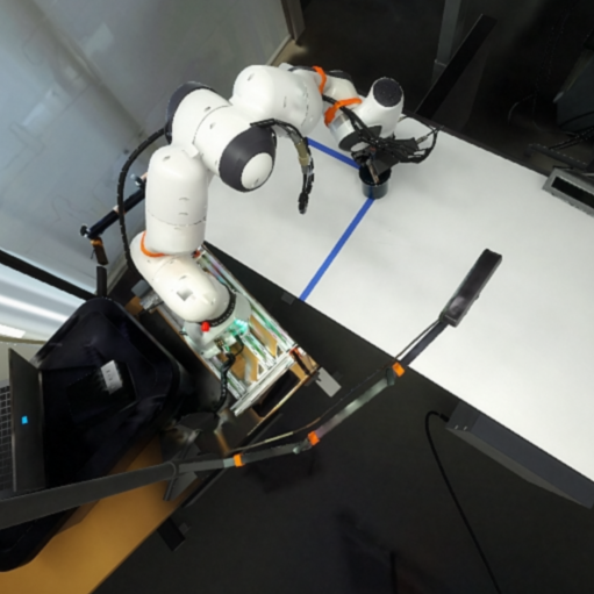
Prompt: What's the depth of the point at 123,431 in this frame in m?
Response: about 0.956 m

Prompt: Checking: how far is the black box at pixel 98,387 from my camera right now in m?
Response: about 0.979 m

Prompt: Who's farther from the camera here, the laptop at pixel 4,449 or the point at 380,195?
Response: the point at 380,195

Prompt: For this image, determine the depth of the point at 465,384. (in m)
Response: about 1.093 m

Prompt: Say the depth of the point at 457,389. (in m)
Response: about 1.093 m

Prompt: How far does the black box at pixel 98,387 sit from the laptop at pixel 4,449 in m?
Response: about 0.314 m

